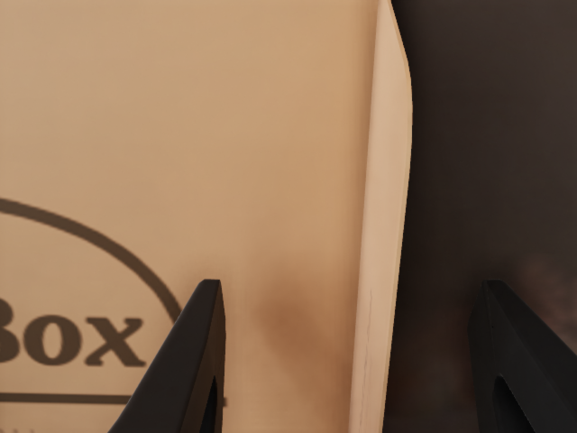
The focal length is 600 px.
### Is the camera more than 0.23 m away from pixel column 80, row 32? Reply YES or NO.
NO

